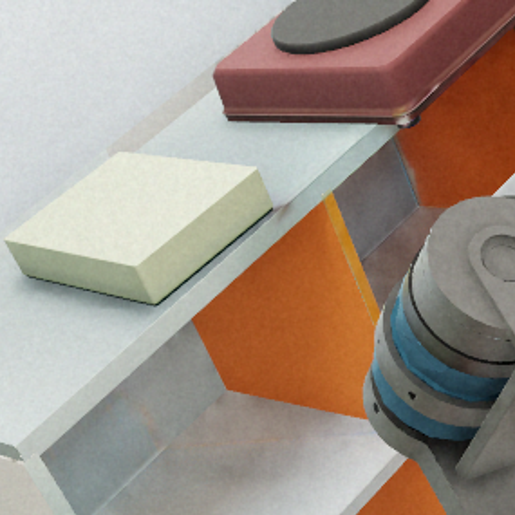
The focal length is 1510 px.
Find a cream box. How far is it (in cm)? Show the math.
Position in the image: (141, 246)
Endpoints: (63, 285), (224, 164)
Size in the image = √((224 − 63)² + (285 − 164)²) = 201 px
True size ≈ 18.9 cm
Distance from the camera = focal length × true size / size in the image = 1510 × 18.9 / 201 = 142.0 cm
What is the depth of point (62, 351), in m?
1.336
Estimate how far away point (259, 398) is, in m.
1.758
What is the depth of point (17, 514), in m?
1.331
